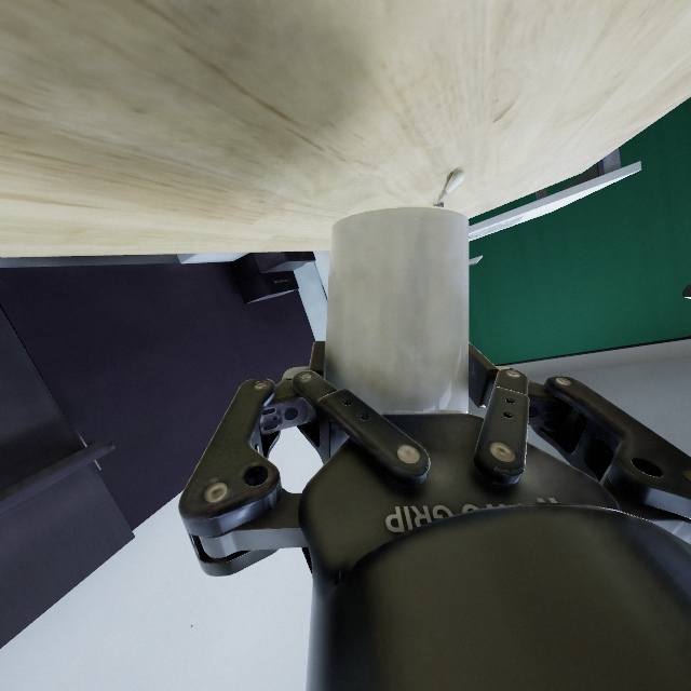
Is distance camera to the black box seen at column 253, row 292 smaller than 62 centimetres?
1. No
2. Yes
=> 1. No
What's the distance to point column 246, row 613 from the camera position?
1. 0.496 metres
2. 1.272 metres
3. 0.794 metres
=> 3. 0.794 metres
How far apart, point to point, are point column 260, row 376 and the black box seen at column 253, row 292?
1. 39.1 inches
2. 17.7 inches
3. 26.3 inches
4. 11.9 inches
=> 4. 11.9 inches
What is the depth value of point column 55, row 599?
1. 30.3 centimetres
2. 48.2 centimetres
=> 2. 48.2 centimetres
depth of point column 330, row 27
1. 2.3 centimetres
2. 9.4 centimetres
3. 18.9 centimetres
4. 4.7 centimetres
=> 2. 9.4 centimetres
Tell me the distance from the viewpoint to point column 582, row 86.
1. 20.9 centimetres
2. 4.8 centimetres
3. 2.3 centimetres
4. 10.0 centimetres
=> 1. 20.9 centimetres
